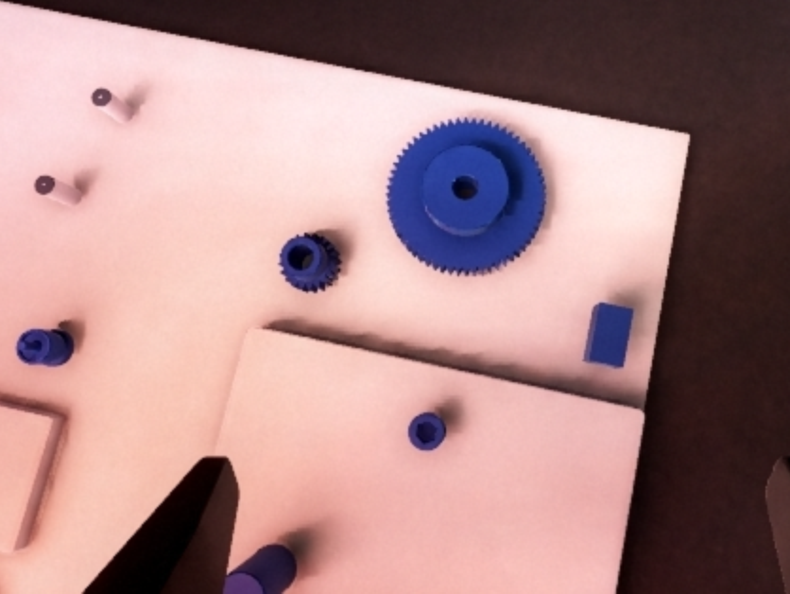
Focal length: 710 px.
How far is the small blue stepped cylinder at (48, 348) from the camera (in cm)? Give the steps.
Actual size ≈ 2.1 cm
Endpoints: (15, 348), (73, 348)
Apparent size = 73 − 15 = 58 px
Distance = focal length × actual size ÷ apparent size = 710 × 2.1 ÷ 58 = 25.7 cm
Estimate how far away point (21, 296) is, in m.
0.284
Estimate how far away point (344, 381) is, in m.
0.263
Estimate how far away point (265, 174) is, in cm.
29.1
